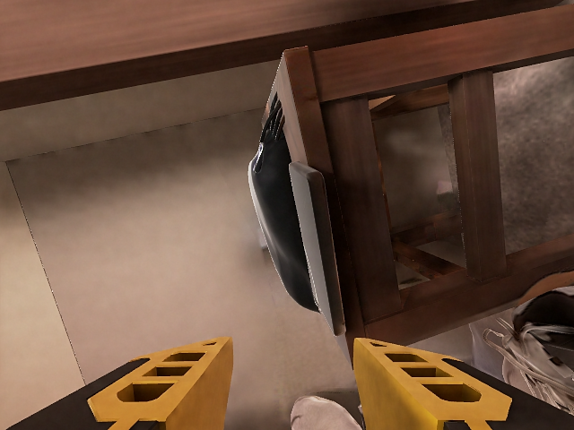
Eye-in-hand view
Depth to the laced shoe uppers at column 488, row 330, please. 31.9 centimetres
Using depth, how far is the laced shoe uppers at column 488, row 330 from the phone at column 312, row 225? 29.1 centimetres
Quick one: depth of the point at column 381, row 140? 57.4 centimetres
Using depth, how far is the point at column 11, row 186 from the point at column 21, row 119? 21.7 centimetres
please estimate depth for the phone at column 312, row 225 21.8 centimetres
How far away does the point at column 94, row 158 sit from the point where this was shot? 48.9 centimetres
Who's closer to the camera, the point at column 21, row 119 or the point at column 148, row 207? the point at column 21, row 119
